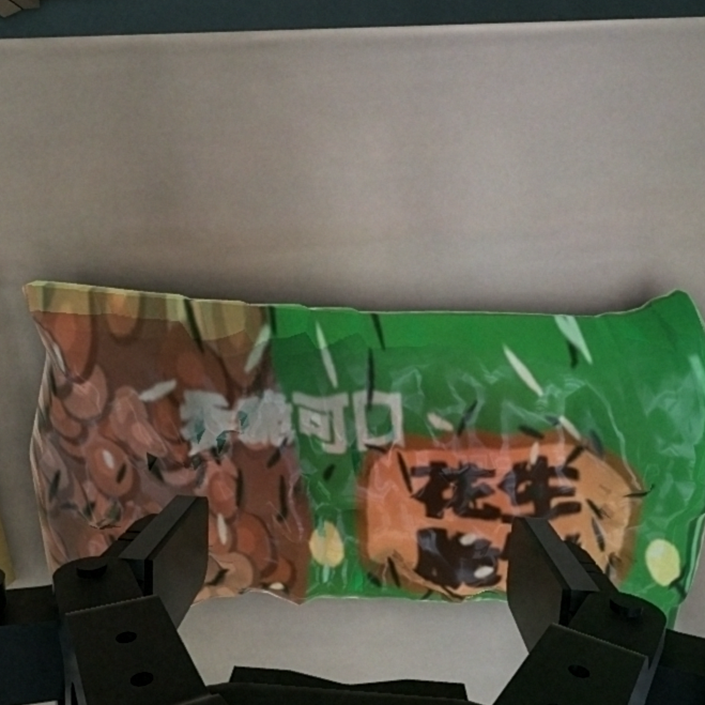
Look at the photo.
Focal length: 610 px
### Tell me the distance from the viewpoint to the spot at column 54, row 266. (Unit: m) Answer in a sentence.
The spot at column 54, row 266 lies at roughly 0.21 meters from the camera.

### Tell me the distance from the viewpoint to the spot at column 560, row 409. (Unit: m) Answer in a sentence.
The spot at column 560, row 409 lies at roughly 0.18 meters from the camera.

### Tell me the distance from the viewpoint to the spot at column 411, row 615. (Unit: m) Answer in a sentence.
The spot at column 411, row 615 lies at roughly 0.22 meters from the camera.

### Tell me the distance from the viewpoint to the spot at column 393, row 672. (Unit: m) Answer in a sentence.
The spot at column 393, row 672 lies at roughly 0.22 meters from the camera.

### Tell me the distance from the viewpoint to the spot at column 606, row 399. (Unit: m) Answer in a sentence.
The spot at column 606, row 399 lies at roughly 0.17 meters from the camera.

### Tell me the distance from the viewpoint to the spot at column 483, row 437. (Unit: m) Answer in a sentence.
The spot at column 483, row 437 lies at roughly 0.18 meters from the camera.

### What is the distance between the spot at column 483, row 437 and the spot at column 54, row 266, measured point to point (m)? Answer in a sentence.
The estimated distance from the spot at column 54, row 266 to the spot at column 483, row 437 is 0.15 meters.

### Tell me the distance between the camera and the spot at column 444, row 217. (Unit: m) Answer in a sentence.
By my estimate, the spot at column 444, row 217 is 0.20 meters from the camera.

